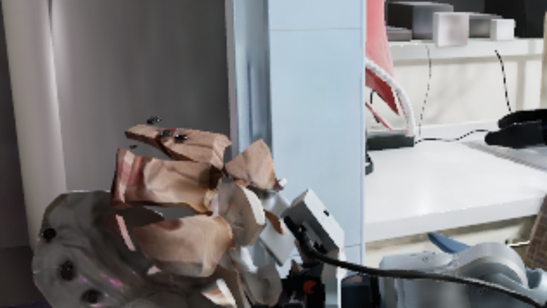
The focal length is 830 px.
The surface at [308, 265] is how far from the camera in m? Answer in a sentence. The camera is 0.66 m from the surface at [308, 265].
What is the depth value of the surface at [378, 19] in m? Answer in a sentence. It's roughly 1.27 m from the lens.
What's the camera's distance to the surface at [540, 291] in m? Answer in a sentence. That's 0.60 m.
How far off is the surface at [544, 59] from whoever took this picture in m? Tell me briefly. 2.13 m or so.
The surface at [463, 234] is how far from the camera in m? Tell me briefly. Approximately 1.55 m.
